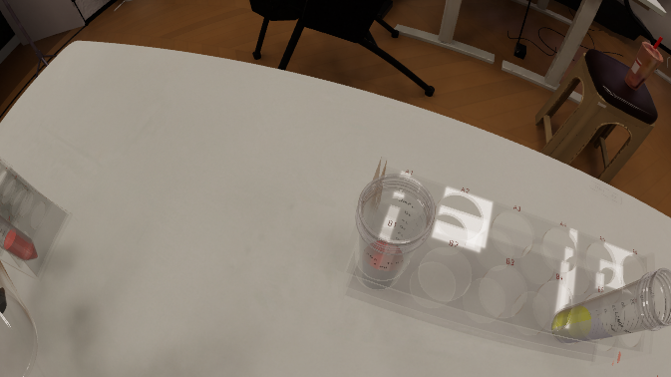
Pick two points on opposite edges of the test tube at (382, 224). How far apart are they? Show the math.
Physical size ~ 3.0 cm
Opposite edges: (355, 219), (428, 235)
Size in pixels = sqrt((428 - 355)**2 + (235 - 219)**2) = 75 px
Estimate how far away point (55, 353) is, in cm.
18.4
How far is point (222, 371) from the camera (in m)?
0.191
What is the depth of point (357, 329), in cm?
20.7
